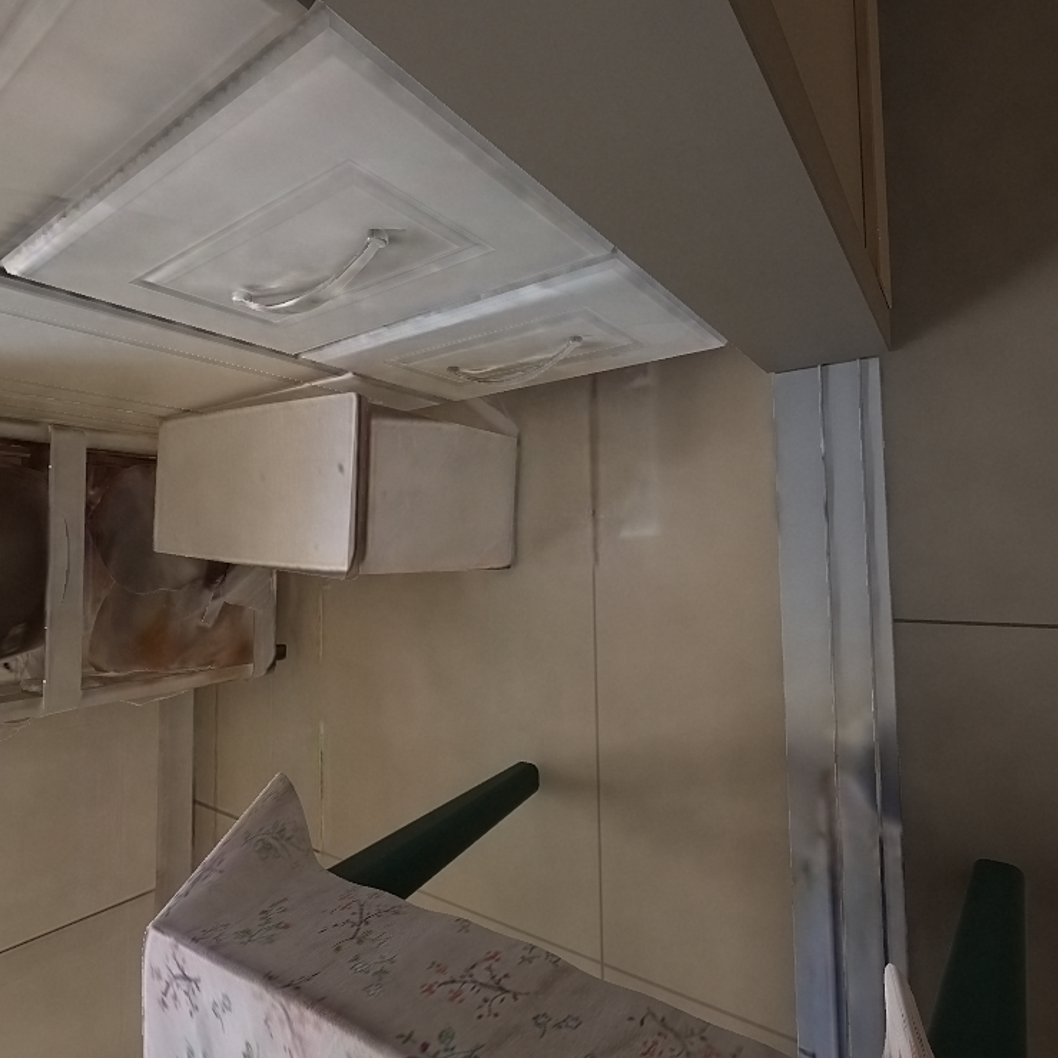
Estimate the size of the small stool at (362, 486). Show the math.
Actual span: about 43.2 cm
Edge pixels: (156, 476), (513, 494)
Span in pixels = sqrt((513 - 156)^2 + (494 - 476)^2) = 357 px
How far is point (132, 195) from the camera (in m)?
0.314
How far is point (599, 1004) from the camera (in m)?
0.333
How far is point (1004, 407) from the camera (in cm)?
51.7
